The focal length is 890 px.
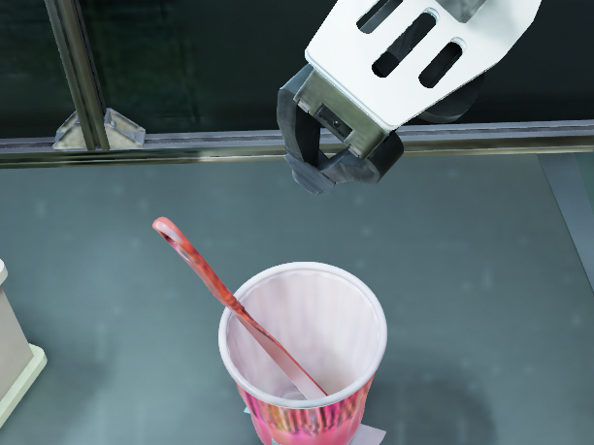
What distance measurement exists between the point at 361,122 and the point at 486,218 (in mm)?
427

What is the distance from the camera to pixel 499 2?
1.156 ft

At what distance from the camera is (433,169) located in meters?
0.76

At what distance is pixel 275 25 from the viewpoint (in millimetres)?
703

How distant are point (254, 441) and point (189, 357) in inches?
3.30

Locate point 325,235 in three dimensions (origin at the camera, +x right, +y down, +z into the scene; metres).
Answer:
(0.023, 0.010, 0.715)

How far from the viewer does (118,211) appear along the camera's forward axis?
29.16 inches

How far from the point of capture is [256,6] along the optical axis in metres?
0.69

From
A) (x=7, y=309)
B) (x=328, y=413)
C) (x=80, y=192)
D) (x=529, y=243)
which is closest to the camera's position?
(x=328, y=413)

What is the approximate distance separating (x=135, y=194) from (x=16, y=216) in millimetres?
100

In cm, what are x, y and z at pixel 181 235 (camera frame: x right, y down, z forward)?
(-6.2, 0.7, 47.6)

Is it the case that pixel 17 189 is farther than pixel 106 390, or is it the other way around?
pixel 17 189

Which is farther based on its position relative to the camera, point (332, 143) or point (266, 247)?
point (332, 143)

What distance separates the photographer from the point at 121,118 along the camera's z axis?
0.77 metres

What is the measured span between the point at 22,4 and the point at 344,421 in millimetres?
407

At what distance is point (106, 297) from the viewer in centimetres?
68.0

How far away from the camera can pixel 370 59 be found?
0.32m
